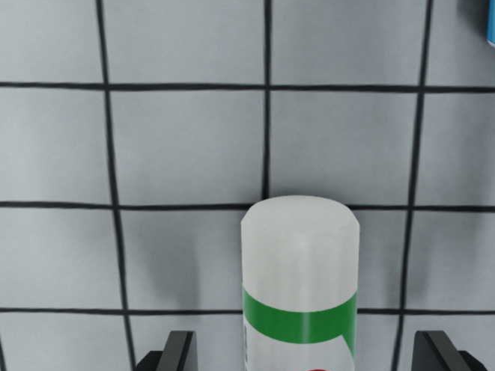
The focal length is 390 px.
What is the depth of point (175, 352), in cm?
10.2
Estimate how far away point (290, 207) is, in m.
0.113
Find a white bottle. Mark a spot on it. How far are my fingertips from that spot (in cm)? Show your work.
Where the fingertips would meet: pixel (305, 358), depth ≈ 11.5 cm
White bottle: pixel (317, 365), depth ≈ 10.1 cm
Ahead = object depth − fingertip depth = 10.1 − 11.5 = -1.4 cm
Right of the fingertips ≈ 0.2 cm
Down from the fingertips ≈ -0.6 cm
Distance = √(ahead² + right² + down²) = √((-1.4)² + 0.2² + (-0.6)²) = 1.5 cm
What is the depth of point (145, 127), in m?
0.121
